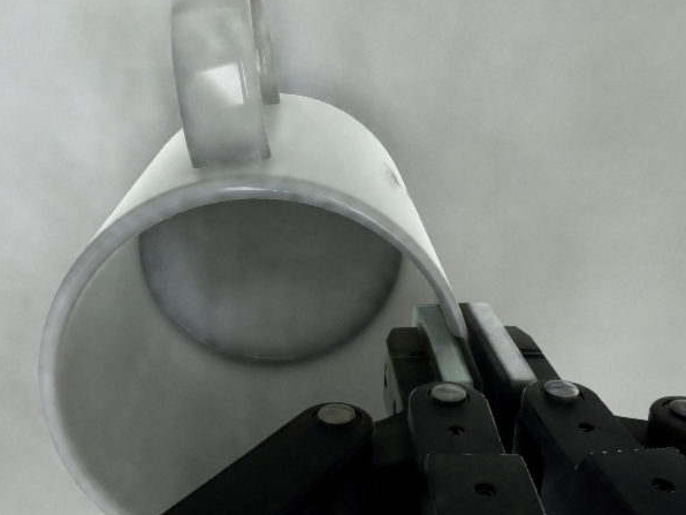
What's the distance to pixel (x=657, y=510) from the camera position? Pixel (x=657, y=510) sits about 92 mm away.
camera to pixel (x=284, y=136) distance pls It's roughly 169 mm from the lens.
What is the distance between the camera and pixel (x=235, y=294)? Its depth is about 235 mm.
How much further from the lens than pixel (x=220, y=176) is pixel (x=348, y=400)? Approximately 74 mm.
